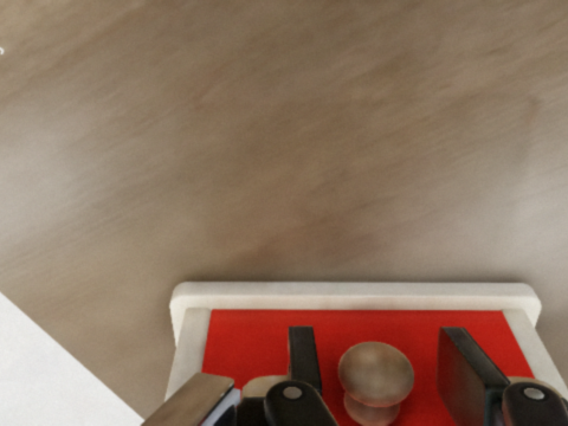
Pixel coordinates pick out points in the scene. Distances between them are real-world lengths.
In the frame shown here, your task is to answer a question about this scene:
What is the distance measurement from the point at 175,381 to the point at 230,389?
2.96 inches

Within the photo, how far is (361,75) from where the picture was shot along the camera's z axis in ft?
0.560

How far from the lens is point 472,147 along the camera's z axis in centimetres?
18.4

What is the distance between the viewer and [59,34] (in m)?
0.163

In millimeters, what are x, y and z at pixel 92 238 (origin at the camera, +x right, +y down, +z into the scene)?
(-74, 10, 206)

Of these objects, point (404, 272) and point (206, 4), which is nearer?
point (206, 4)

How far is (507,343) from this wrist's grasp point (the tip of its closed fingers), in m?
0.061

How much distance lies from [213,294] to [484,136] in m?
0.115

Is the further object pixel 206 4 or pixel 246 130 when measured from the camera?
pixel 246 130

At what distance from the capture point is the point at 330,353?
19.2cm

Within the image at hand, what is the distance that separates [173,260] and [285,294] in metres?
0.047

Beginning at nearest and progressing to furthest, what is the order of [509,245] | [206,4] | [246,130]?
[206,4]
[246,130]
[509,245]

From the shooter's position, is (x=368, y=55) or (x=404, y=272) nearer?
(x=368, y=55)

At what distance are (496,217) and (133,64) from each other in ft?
0.458

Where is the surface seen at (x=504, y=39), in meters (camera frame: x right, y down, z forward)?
(0.068, -0.053, 0.165)

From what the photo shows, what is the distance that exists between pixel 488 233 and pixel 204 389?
13.6 cm

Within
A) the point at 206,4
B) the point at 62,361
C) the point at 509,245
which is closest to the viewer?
the point at 206,4

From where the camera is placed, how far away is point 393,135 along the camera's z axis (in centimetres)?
18.2

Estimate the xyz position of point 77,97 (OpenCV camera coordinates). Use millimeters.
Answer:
(-68, -38, 175)

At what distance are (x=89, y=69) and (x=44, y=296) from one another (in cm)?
10.4

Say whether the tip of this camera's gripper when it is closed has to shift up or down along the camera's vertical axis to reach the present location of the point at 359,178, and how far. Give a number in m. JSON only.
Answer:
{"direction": "up", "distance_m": 0.055}

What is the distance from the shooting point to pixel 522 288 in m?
0.213

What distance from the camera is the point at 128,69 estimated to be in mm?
169

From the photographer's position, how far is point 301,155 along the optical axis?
0.186m

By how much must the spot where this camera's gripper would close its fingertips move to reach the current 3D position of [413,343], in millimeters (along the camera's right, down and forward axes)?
(19, 5, 30)

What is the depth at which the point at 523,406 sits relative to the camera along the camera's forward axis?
0.373ft

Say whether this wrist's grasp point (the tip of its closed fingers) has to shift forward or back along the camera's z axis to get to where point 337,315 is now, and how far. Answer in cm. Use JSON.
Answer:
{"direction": "forward", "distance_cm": 4.2}
